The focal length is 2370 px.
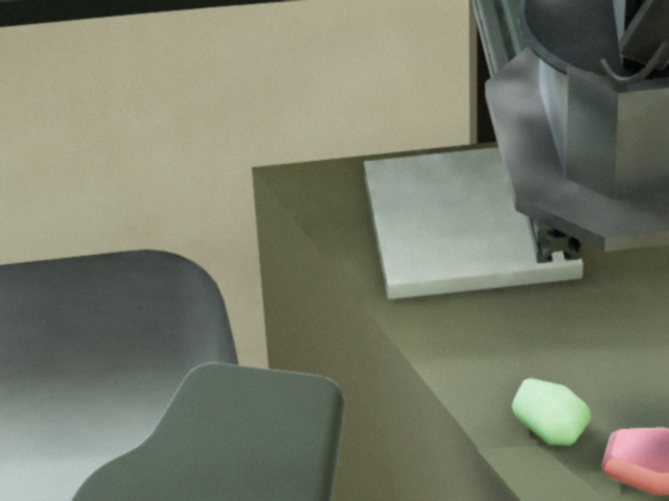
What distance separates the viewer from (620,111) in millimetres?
1007

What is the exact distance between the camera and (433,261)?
52.16 inches

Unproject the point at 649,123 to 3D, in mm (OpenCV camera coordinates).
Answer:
(135, -54, 1013)

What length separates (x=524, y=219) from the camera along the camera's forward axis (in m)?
1.35

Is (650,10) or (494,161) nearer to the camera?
(650,10)

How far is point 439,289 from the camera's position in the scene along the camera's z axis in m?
1.32

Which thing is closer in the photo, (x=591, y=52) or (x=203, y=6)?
(x=591, y=52)

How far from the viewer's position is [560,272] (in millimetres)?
1321

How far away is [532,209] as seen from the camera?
3.416 feet

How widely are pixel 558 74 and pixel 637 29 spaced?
0.07 m

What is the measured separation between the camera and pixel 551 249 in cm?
104.8

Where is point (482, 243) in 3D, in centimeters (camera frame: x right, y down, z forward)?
(8.3, -0.4, 133.4)

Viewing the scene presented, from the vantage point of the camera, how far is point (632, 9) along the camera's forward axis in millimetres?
989

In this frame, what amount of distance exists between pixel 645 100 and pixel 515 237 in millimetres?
339

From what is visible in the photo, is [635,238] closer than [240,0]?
Yes

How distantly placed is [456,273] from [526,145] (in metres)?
0.25

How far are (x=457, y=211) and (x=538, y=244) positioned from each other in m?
0.30
